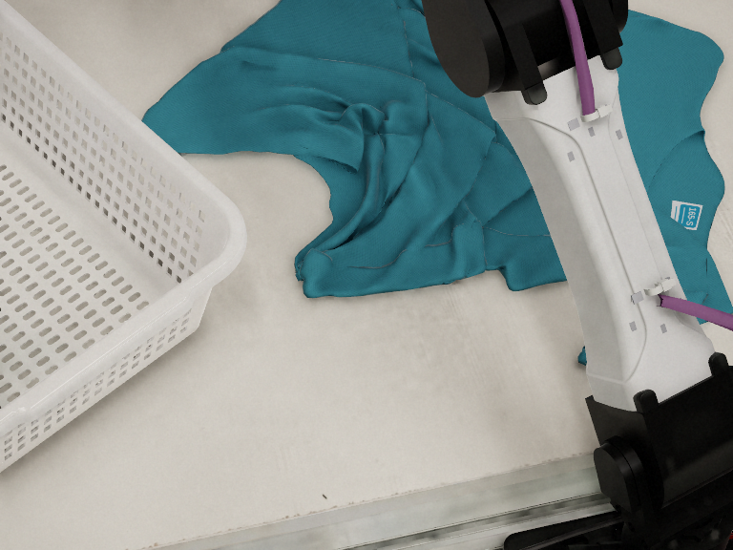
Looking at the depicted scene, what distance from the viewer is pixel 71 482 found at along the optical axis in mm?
1143

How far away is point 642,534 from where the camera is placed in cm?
102.4

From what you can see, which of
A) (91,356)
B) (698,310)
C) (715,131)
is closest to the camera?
(698,310)

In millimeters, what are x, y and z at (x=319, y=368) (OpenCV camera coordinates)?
(-32, 63, 1199)

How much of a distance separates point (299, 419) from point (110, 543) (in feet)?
0.493

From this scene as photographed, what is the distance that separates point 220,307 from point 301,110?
181mm

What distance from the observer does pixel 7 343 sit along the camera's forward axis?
47.34 inches

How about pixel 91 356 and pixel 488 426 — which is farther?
pixel 488 426

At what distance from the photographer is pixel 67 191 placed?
1.270m

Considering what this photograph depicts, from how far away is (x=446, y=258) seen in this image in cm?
125.3

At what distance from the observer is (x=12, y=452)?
1.123 metres

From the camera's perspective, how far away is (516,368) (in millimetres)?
1201

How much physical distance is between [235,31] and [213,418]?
0.357 meters

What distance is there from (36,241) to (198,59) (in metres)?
0.210

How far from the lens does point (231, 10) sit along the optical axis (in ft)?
4.595

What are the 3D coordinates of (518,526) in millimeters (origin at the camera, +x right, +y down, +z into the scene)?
(99, 164, 1150)

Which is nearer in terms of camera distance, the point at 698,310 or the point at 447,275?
the point at 698,310

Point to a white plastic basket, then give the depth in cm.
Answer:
(214, 261), 111.2 cm
